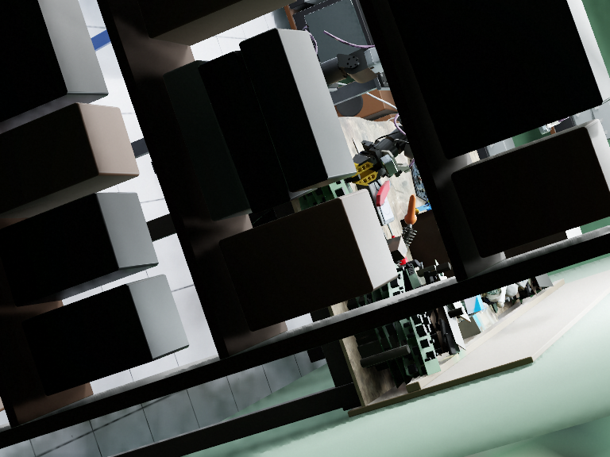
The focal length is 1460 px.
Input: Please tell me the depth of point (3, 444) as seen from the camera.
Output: 271 centimetres
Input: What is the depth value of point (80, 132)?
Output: 272 centimetres
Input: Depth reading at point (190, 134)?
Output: 264 centimetres
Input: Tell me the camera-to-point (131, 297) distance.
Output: 271 centimetres
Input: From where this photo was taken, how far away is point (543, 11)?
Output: 239 centimetres
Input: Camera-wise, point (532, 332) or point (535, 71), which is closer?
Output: point (535, 71)
